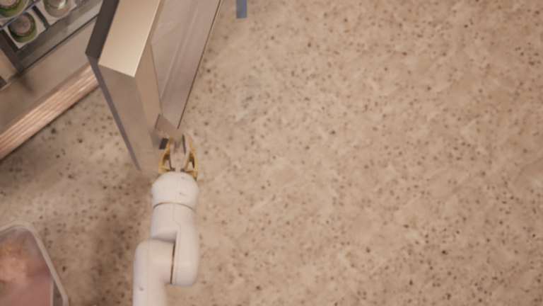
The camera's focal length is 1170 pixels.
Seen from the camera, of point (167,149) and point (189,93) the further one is point (189,93).
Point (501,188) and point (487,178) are 0.05 metres apart.
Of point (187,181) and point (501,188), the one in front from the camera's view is point (187,181).
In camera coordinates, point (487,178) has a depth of 3.47 metres.
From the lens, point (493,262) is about 3.44 metres away.
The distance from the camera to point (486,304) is 3.42 metres.
